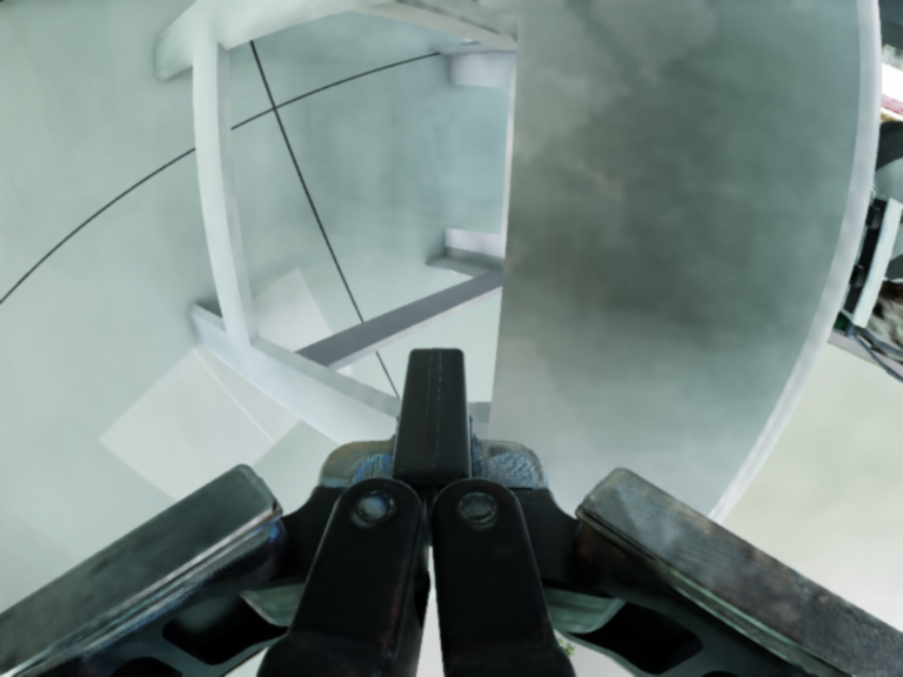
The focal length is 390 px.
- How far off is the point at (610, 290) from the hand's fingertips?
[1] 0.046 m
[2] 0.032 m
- [1]
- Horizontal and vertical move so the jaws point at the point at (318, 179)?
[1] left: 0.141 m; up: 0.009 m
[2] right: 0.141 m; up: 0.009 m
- [1]
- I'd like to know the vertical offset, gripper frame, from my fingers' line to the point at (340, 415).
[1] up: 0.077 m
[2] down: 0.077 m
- [2]
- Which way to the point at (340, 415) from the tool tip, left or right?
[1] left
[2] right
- [1]
